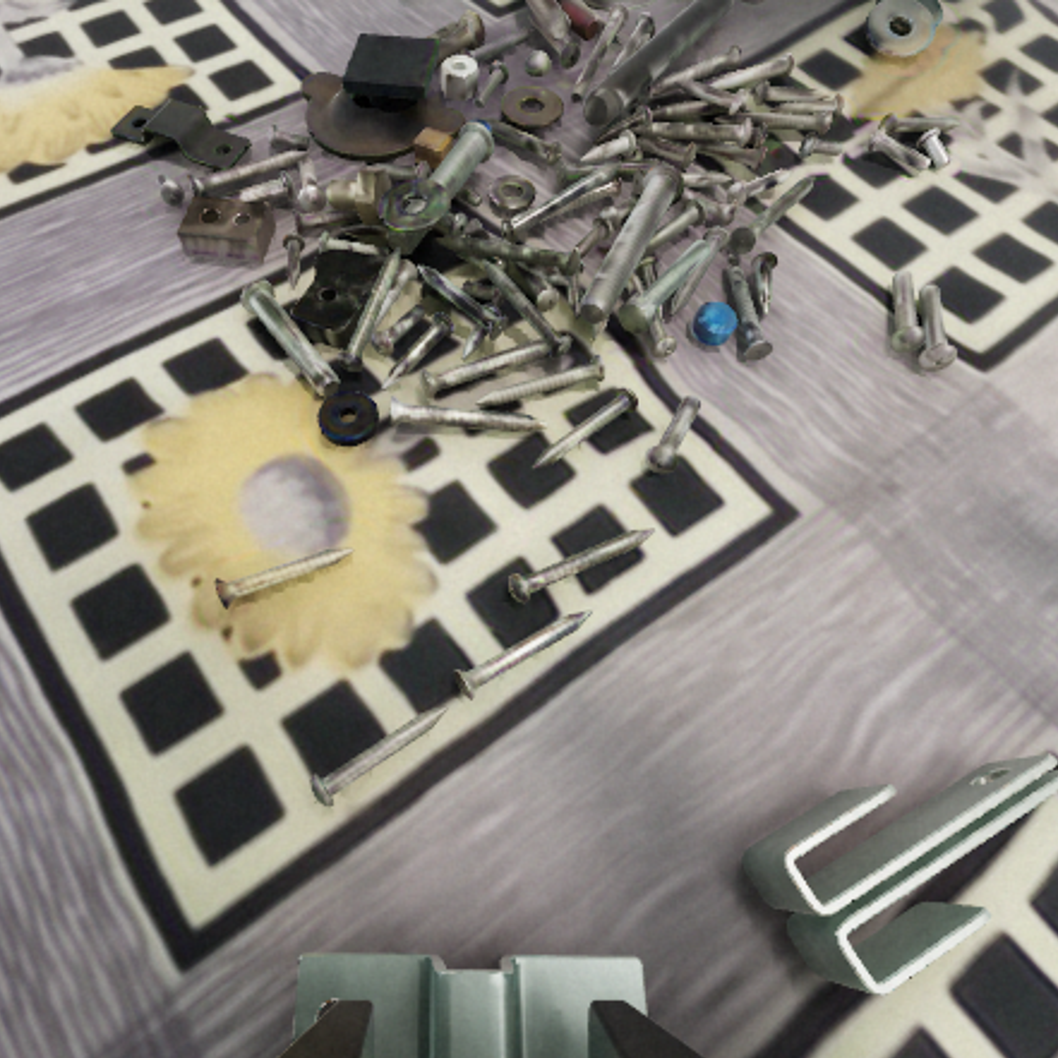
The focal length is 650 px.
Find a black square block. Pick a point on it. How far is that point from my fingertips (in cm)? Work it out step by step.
Where the fingertips would meet: at (480, 1047), depth ≈ 7.7 cm
Black square block: at (389, 63), depth ≈ 15.4 cm
Ahead = object depth − fingertip depth = 15.4 − 7.7 = 7.7 cm
Right of the fingertips ≈ -1.6 cm
Down from the fingertips ≈ -17.6 cm
Straight-line distance = √(ahead² + right² + down²) = √(7.7² + (-1.6)² + (-17.6)²) = 19.3 cm
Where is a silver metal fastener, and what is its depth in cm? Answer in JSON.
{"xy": [257, 301], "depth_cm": 13.7}
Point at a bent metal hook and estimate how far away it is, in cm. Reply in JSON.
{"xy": [826, 888], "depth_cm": 9.1}
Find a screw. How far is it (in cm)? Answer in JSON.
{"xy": [792, 195], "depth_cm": 15.4}
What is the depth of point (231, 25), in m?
0.188
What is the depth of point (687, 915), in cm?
9.7
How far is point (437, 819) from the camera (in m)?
0.102
